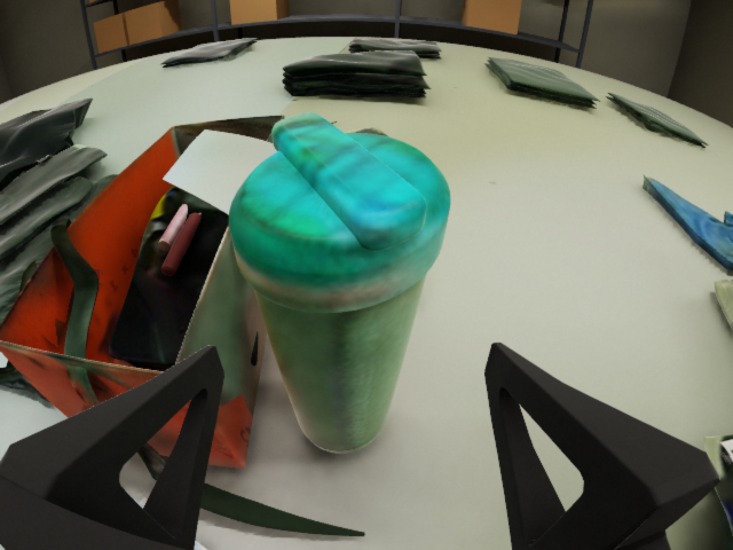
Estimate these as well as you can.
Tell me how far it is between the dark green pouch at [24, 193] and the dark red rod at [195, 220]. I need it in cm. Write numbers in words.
fifty-one centimetres
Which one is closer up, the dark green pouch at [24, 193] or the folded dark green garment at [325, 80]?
the dark green pouch
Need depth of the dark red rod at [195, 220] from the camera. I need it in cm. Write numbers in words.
twenty-nine centimetres
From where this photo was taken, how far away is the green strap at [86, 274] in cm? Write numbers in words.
eighteen centimetres
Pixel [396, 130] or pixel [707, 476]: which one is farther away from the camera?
pixel [396, 130]
